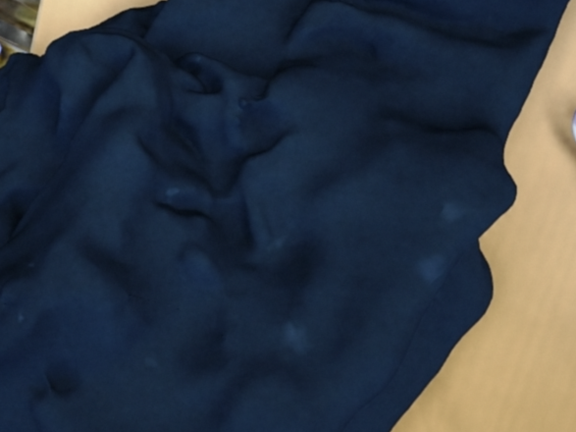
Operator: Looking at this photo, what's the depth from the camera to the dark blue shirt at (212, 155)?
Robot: roughly 29.9 cm
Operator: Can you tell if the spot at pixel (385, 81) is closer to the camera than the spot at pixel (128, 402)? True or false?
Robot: false
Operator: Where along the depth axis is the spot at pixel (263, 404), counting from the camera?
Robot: roughly 26.3 cm
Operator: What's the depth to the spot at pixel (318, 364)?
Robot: roughly 27.4 cm
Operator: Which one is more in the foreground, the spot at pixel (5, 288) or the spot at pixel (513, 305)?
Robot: the spot at pixel (5, 288)
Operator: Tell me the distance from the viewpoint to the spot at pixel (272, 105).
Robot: roughly 29.1 cm
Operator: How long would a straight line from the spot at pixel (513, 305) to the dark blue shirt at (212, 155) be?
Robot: roughly 15.0 cm
